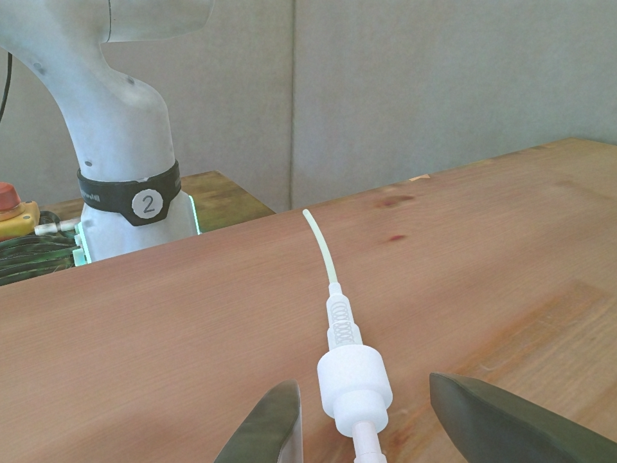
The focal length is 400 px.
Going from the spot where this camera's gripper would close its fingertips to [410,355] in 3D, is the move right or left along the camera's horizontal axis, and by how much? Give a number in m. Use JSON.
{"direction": "right", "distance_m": 0.029}

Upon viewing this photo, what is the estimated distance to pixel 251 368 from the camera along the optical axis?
18.5cm

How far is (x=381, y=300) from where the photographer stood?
0.233 m

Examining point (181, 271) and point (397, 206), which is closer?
point (181, 271)

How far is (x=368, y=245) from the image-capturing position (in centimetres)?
29.1

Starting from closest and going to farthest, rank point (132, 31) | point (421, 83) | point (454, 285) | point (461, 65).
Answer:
point (454, 285), point (132, 31), point (461, 65), point (421, 83)

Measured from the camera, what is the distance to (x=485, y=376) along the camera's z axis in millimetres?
186

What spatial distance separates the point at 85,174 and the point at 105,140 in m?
0.059

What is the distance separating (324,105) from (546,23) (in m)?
0.528

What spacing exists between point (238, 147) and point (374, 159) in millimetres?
381

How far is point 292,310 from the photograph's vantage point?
0.223 m

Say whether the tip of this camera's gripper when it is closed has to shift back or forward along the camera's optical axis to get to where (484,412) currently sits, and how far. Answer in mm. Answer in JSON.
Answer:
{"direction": "back", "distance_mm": 32}

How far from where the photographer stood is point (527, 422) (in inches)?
4.06

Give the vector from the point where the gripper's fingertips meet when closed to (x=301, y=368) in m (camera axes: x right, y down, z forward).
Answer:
(-0.024, 0.002, 0.040)

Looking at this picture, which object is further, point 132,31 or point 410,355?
point 132,31

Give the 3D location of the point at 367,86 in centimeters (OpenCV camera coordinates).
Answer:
(12.8, -32.2, 88.8)

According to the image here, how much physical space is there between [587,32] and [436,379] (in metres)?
0.613

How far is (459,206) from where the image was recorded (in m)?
0.356

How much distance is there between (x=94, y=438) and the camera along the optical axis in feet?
0.493

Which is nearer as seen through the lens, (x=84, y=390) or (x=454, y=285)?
(x=84, y=390)

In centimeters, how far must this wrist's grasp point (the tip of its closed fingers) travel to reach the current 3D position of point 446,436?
3.9

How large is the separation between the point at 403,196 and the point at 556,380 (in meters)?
0.215

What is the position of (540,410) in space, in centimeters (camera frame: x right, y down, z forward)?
(6.2, 4.8, 11.0)

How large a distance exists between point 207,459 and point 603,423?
158 millimetres

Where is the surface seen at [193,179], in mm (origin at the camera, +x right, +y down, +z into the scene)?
(-243, -110, 817)

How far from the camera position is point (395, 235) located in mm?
305

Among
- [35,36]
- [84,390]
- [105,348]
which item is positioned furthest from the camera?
[35,36]
